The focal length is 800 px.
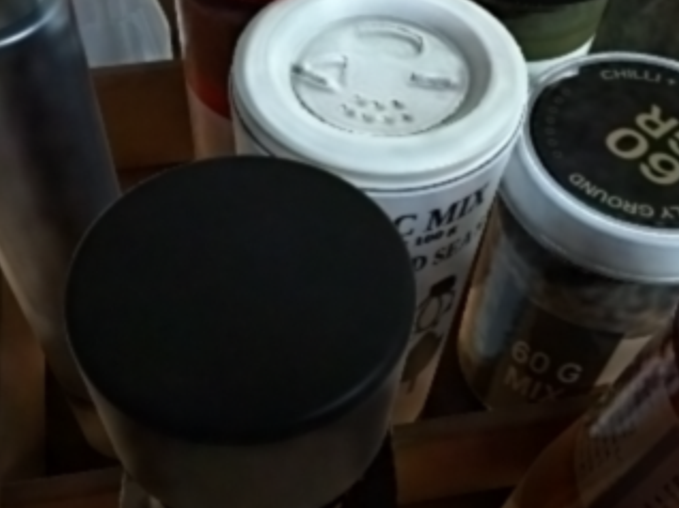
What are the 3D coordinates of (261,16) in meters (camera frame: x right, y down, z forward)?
(-0.014, -0.042, 0.142)

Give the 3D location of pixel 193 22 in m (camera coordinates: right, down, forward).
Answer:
(-0.033, -0.051, 0.179)

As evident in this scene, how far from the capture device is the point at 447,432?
0.17 metres

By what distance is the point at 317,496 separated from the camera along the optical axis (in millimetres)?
66

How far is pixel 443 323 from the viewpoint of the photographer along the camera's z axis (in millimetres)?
172

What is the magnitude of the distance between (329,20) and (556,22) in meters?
0.07

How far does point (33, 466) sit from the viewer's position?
0.19 meters

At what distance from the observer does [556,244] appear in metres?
0.16

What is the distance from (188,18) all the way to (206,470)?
143 mm

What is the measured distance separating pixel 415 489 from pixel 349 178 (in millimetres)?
102

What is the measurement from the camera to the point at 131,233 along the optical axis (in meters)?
0.06

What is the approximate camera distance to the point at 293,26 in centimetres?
14.1

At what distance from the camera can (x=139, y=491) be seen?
0.10 m

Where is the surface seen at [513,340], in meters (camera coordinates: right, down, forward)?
(0.040, 0.021, 0.190)

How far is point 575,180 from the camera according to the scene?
0.510ft
